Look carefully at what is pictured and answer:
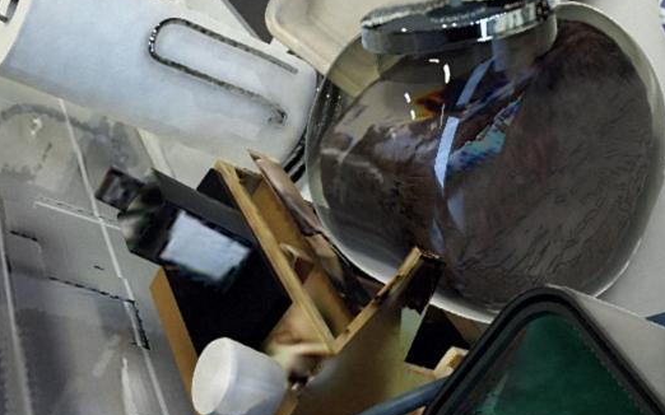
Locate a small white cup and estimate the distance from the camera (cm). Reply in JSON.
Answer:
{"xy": [255, 395], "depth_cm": 58.2}

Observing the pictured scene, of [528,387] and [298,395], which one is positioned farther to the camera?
[298,395]

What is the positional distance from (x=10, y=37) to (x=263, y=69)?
248 millimetres

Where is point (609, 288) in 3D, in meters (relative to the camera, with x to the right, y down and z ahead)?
(0.183, 0.054, 0.681)

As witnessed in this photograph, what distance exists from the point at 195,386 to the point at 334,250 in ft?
0.45

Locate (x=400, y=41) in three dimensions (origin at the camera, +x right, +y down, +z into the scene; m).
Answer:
(0.040, -0.099, 0.610)

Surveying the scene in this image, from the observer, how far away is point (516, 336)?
1.447 ft

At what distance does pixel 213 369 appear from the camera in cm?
59.0

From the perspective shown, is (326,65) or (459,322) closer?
(459,322)

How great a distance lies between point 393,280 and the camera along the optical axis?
0.57 m

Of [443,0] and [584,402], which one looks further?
[443,0]

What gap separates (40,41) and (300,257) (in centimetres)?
37.0

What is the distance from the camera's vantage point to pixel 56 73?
3.009ft

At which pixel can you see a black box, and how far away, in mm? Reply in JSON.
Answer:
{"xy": [154, 225], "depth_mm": 616}

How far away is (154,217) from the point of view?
61.3cm

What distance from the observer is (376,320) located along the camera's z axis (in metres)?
0.57

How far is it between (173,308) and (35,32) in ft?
1.00

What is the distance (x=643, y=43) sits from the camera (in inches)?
28.54

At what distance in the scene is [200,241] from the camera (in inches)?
24.94
